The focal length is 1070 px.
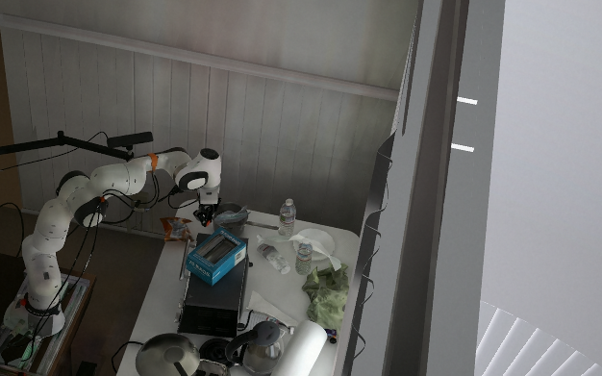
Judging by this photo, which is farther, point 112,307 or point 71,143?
point 112,307

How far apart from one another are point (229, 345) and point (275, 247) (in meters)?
0.649

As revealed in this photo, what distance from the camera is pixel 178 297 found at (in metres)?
4.201

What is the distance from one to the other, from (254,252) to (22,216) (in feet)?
5.175

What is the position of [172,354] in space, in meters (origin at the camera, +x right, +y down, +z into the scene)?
(-0.382, 0.496, 3.191)

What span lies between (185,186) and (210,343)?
64.4cm

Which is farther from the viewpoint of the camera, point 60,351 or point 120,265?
point 120,265

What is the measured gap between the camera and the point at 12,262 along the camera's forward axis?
4286mm

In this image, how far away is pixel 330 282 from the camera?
4.280 m

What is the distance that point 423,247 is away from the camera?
223.2 centimetres

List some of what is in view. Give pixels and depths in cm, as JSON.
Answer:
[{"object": "white roll", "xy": [290, 365], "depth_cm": 388.3}, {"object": "black box-shaped appliance", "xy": [199, 303], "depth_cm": 393.2}, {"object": "water bottle", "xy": [287, 230], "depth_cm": 443.5}, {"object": "blue box", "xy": [219, 253], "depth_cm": 404.9}, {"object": "orange snack bag", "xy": [175, 232], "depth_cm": 438.2}, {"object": "lamp", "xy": [163, 354], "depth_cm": 323.8}]

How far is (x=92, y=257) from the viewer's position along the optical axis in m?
5.267

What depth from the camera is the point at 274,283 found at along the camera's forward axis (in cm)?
430.1

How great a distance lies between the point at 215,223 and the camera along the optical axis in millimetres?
4386

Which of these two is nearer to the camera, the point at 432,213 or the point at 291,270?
the point at 432,213

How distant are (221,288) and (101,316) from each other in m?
1.231

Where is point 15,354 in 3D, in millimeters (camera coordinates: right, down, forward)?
(-1061, 619, 3987)

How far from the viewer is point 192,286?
3985 millimetres
